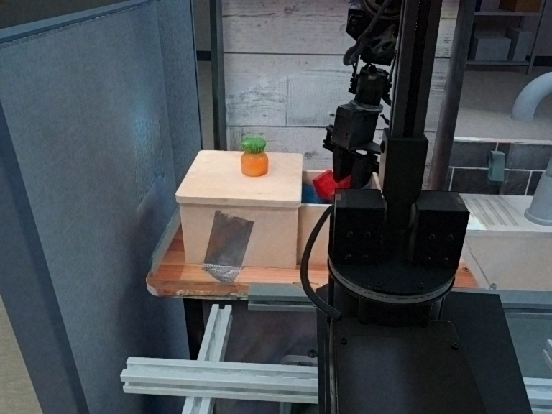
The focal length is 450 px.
Prompt: What distance is the tap spout near x=529, y=91 from the camera at? Measure in cm.
Response: 59.0 centimetres.

Prompt: Estimate the distance that separates the tap spout near x=529, y=91 and the light wooden drawer cabinet near x=238, y=214. Measure in cm.
Response: 41.3 centimetres.

Prompt: Please identify which of the surface at x=202, y=275 and the surface at x=67, y=402 is nearest the camera.
Response: The surface at x=67, y=402.

Prompt: Estimate the camera's range to the orange toy near x=253, y=166. Measure in cm.
Response: 57.0 centimetres.

Prompt: Which is the more faraway one, the light wooden drawer cabinet near x=238, y=214 or the surface at x=364, y=251?
Response: The light wooden drawer cabinet near x=238, y=214.

Prompt: Give me the range from the camera to the surface at x=220, y=305. Measure in cm.
Response: 57.3 centimetres.

